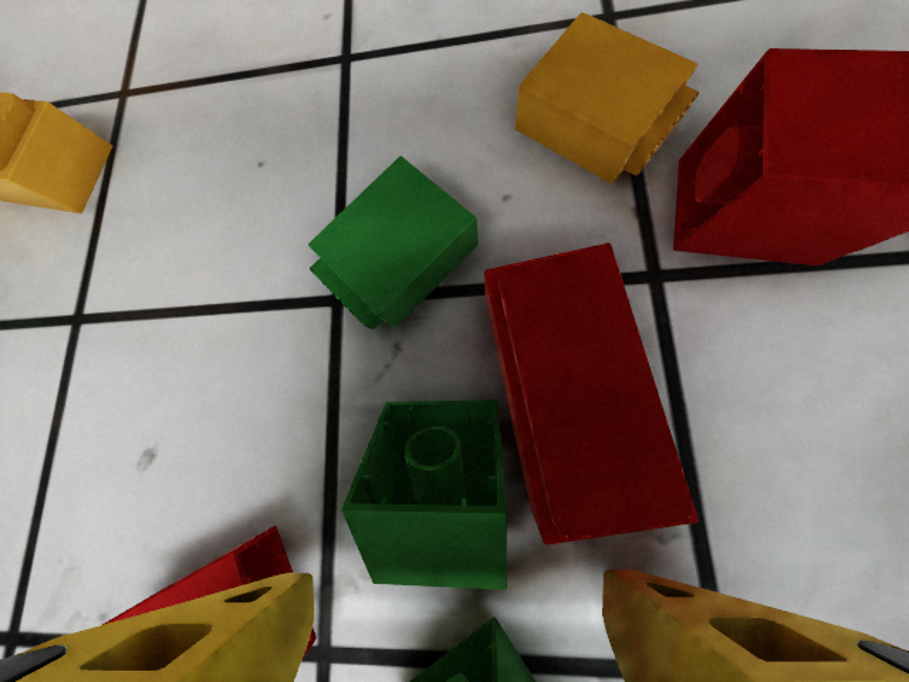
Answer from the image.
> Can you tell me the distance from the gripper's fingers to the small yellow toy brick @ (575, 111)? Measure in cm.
The small yellow toy brick @ (575, 111) sits 12.8 cm from the gripper's fingertips.
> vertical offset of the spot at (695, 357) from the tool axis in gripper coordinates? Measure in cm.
The up/down move of the end effector in its own frame that lines it up with the spot at (695, 357) is 5.2 cm up.
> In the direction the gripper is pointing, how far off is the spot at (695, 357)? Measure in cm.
Projected onto the approach axis, the distance from the fingertips to the spot at (695, 357) comes to 2.0 cm.
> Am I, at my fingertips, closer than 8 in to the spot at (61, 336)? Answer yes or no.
yes
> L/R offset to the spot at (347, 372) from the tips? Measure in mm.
Taken left-right from the claw, the spot at (347, 372) is located 34 mm left.
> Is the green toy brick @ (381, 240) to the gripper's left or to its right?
In the photo, the green toy brick @ (381, 240) is found to the left of the gripper.
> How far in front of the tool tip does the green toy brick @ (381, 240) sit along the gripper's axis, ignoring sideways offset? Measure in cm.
To be level with the green toy brick @ (381, 240), the gripper must still advance 2.1 cm.
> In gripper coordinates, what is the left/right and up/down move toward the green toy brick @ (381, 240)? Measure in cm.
Aligning the claw with the green toy brick @ (381, 240) in the gripper's frame takes 2.1 cm left and 8.4 cm up.
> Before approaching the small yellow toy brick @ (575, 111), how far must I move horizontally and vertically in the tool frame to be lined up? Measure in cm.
Aligning the claw with the small yellow toy brick @ (575, 111) in the tool frame takes 3.4 cm right and 12.1 cm up.
